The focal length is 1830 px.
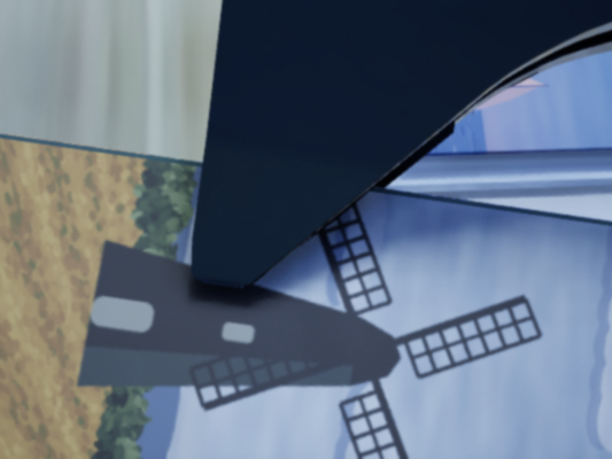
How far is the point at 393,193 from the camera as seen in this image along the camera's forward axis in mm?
363

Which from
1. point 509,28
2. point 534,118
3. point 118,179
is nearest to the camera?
point 509,28

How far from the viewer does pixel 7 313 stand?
357 mm

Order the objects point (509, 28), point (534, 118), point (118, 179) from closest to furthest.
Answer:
point (509, 28)
point (118, 179)
point (534, 118)

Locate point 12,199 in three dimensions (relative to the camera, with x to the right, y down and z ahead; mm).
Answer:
(-59, -6, 364)

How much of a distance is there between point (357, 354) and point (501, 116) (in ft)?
0.812

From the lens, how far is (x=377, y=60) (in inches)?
13.51

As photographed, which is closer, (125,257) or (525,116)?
(125,257)

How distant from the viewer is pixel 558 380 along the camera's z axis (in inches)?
13.87

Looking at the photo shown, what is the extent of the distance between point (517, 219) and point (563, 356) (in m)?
0.029

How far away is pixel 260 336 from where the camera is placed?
0.355m

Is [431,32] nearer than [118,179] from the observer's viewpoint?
Yes

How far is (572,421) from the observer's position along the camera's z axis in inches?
13.78

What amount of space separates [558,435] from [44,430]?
0.323 ft

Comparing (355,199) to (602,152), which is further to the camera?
(602,152)

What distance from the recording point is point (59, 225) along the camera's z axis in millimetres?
362

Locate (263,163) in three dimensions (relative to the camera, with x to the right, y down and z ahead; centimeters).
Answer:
(-0.8, -1.3, 35.1)

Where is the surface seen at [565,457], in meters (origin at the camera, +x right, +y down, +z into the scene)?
(0.049, 0.043, 0.348)

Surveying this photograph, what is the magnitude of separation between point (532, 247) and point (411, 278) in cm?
2.5

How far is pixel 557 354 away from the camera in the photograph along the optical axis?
354mm

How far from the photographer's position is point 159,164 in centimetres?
36.6

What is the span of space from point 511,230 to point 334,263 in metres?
0.036
